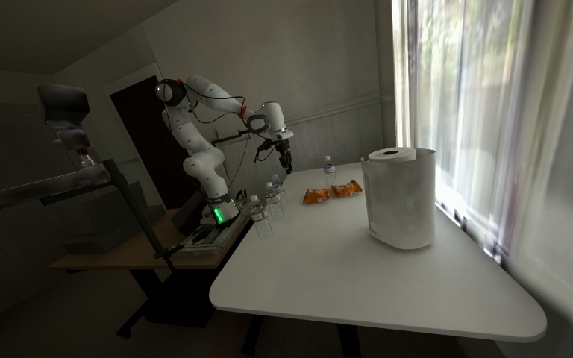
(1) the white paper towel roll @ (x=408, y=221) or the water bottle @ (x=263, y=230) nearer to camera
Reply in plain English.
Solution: Closer: the white paper towel roll
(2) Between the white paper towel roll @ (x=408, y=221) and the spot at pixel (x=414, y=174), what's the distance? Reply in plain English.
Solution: 5.5 in
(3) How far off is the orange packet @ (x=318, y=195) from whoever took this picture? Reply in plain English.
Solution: Estimated at 37.2 in.
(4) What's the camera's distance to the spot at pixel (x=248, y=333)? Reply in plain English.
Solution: Somewhere near 40.5 in.
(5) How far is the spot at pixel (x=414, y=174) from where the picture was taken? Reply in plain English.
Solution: Its depth is about 17.6 in.
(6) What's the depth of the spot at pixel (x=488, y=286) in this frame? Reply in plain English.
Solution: About 15.6 in.
